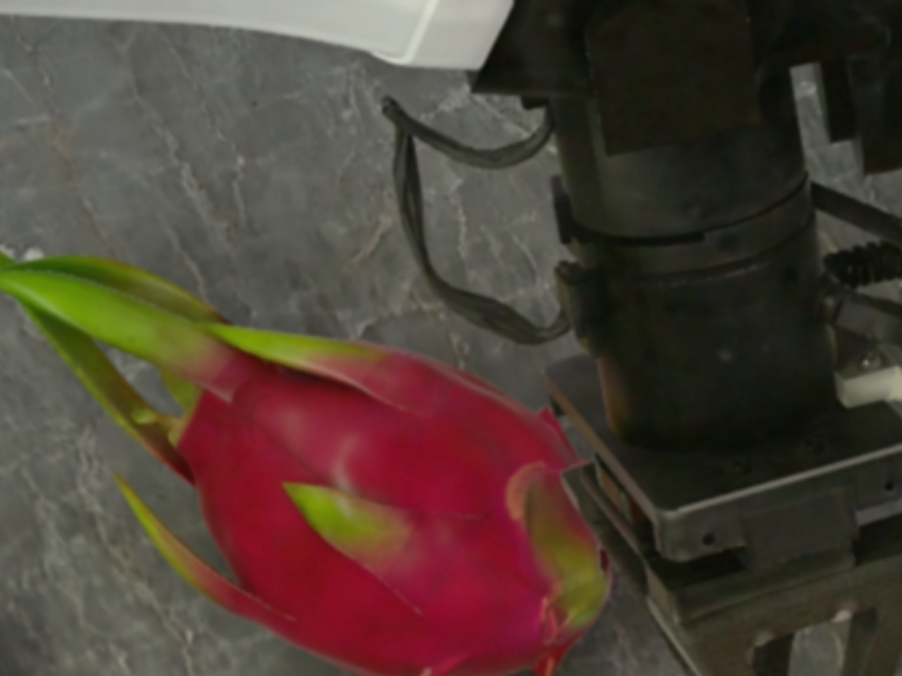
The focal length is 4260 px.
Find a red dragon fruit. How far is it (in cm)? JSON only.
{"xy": [414, 497], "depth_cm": 112.3}
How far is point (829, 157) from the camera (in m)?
1.275
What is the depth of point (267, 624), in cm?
115.7
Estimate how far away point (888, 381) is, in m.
1.013
